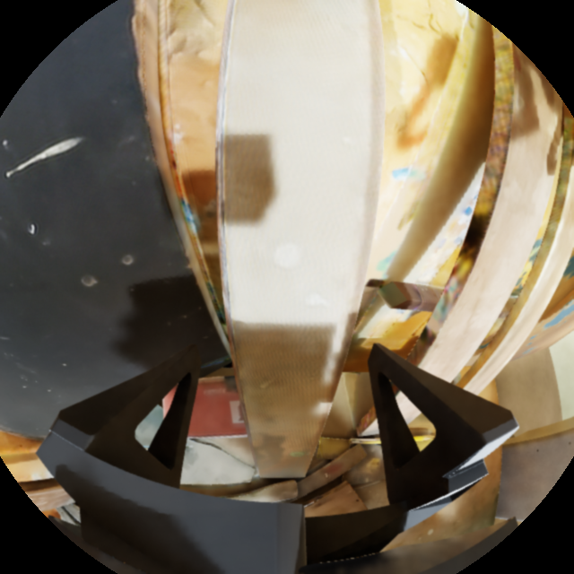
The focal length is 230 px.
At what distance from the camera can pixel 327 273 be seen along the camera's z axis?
3.59 inches

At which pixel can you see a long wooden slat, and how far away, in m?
[327,134], 0.066 m

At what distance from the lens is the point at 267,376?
11.9 centimetres

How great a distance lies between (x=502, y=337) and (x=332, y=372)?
20.3 centimetres

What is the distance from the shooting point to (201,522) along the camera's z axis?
2.4cm

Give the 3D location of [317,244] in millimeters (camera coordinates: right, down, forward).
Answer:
(12, -16, 85)

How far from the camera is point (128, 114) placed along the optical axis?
65mm

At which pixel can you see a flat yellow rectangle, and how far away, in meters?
(330, 451), 0.250 meters

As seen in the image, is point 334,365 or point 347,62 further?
point 334,365

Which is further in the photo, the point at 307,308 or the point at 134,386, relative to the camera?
the point at 307,308

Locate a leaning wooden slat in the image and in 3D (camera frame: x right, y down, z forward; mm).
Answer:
[471,304], at (133, 13, 128)

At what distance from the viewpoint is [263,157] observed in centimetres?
7.0

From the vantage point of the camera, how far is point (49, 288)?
0.090 metres

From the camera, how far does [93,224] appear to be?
9.1 cm

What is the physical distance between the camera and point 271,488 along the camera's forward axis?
0.682ft

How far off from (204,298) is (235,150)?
0.462 feet

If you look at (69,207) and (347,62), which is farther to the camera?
(69,207)

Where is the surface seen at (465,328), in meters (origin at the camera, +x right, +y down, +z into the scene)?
(0.142, 0.033, 0.141)

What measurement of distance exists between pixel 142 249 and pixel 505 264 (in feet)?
0.804

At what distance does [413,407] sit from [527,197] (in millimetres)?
234
